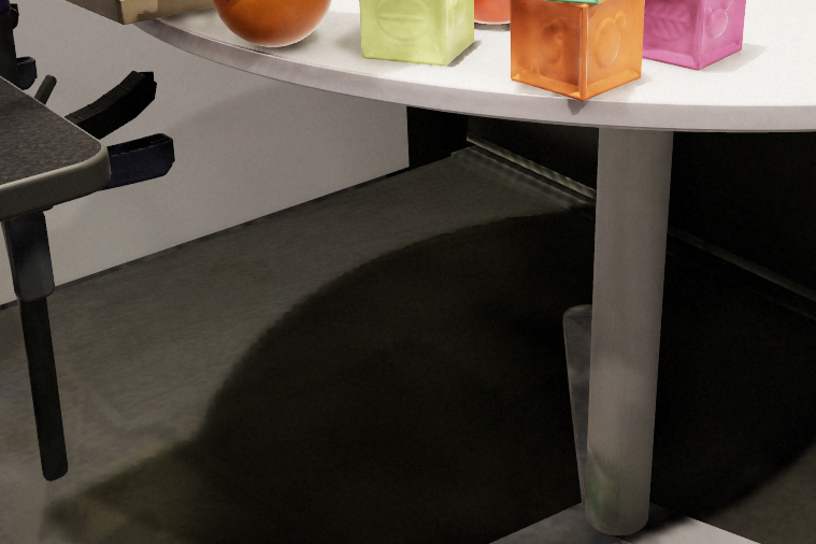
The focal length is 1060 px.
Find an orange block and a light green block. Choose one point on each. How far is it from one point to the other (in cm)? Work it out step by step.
Orange block: at (553, 41), depth ≈ 57.3 cm
Light green block: at (428, 8), depth ≈ 61.6 cm
Offset in the image plane ≈ 7.5 cm
Depth offset = 61.6 - 57.3 = 4.3 cm
Distance = √(offset in the image plane² + depth offset²) = √(7.5² + 4.3²) = 8.6 cm
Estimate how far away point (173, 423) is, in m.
1.492
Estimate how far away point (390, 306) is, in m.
1.793
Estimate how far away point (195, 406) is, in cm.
152.8
